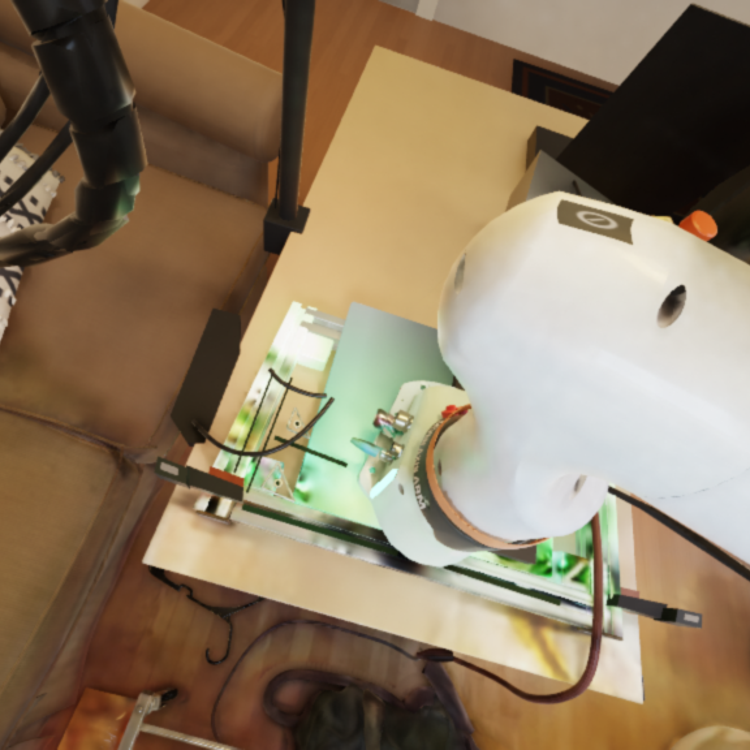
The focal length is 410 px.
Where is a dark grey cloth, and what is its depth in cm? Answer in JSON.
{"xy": [418, 728], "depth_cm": 99.6}
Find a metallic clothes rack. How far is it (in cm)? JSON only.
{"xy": [152, 701], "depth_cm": 89.0}
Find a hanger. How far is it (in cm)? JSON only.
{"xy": [156, 572], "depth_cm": 107.1}
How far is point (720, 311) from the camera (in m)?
0.142
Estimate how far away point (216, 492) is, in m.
0.440
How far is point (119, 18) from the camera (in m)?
0.870
